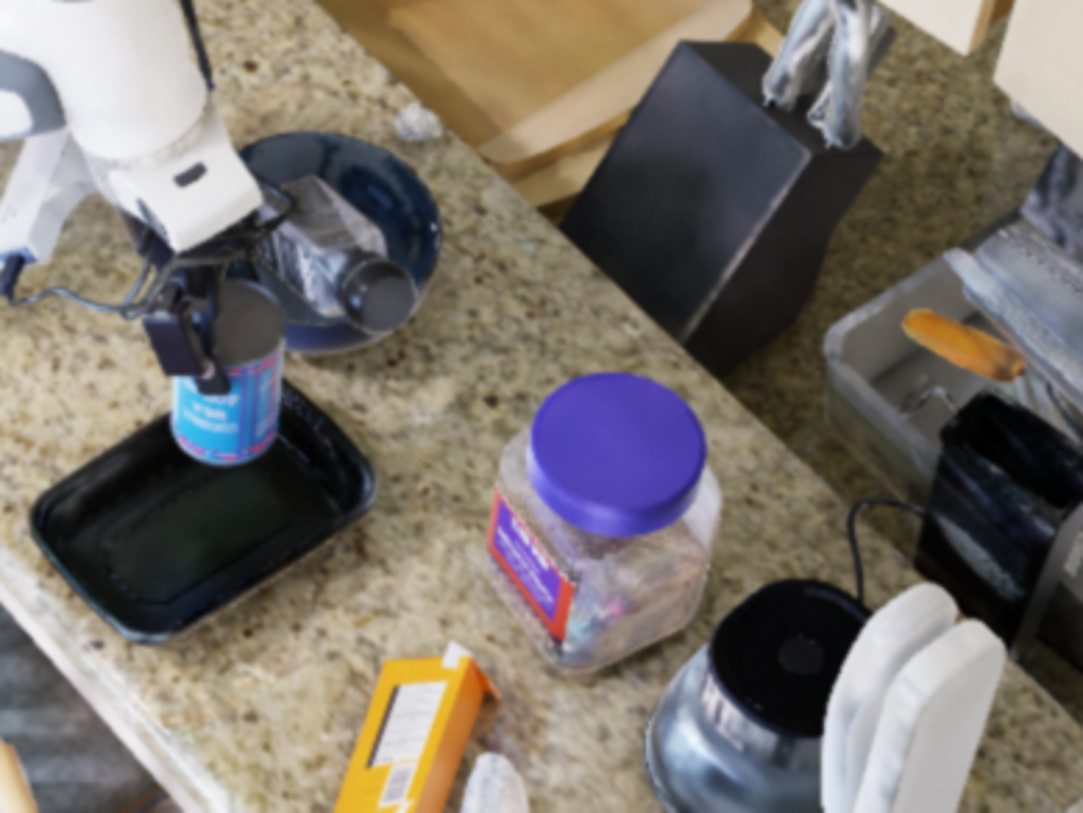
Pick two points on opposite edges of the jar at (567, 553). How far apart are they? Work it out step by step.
Physical size ≈ 14.7 cm
Opposite edges: (487, 537), (704, 582)
Apparent size = √((704 − 487)² + (582 − 537)²) = 222 px
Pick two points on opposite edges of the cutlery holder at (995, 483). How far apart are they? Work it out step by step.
Physical size ≈ 10.4 cm
Opposite edges: (930, 489), (1069, 553)
Apparent size = √((1069 − 930)² + (553 − 489)²) = 153 px
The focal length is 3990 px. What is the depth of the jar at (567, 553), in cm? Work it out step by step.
Depth = focal length × physical size / apparent size = 3990 × 14.7 / 222 = 264.2 cm
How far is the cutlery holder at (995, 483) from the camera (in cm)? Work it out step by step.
Depth = focal length × physical size / apparent size = 3990 × 10.4 / 153 = 271.2 cm
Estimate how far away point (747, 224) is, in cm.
285.9
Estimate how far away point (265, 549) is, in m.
2.715
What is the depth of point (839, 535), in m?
2.750
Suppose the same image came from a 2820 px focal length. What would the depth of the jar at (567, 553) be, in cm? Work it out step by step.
Depth = focal length × physical size / apparent size = 2820 × 14.7 / 222 = 186.7 cm
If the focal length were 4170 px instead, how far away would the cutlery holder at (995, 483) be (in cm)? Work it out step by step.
Depth = focal length × physical size / apparent size = 4170 × 10.4 / 153 = 283.5 cm
